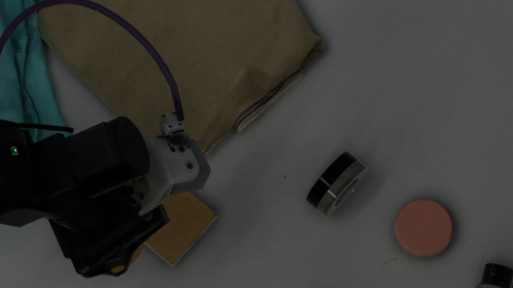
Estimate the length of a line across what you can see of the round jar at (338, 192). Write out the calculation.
Real size ≈ 6.4 cm
Edge pixels: (321, 213), (363, 163)
Size in pixels = √((363 − 321)² + (213 − 163)²) = 65 px
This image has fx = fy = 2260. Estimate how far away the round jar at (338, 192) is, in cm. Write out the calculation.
Distance from the camera = focal length × real size / size in pixels = 2260 × 6.4 / 65 = 222.5 cm
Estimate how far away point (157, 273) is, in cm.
222.8
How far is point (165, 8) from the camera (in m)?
2.29
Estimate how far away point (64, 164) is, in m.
1.97
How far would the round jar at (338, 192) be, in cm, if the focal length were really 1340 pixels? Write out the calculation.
Distance from the camera = focal length × real size / size in pixels = 1340 × 6.4 / 65 = 131.9 cm
